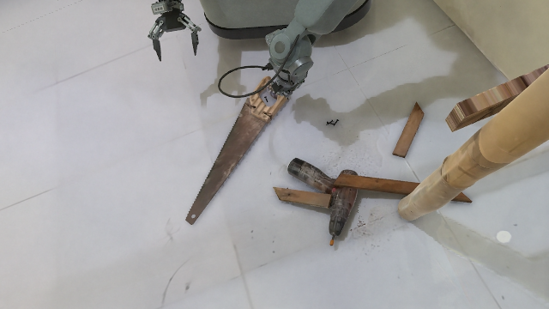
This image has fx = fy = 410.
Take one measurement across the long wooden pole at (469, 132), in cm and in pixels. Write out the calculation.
Physical size ≈ 10.4 cm
Endpoints: (453, 107), (494, 171)
Size in the image = √((494 - 453)² + (171 - 107)²) = 76 px
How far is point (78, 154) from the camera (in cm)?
136.1
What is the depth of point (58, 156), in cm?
137.5
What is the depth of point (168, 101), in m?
1.398
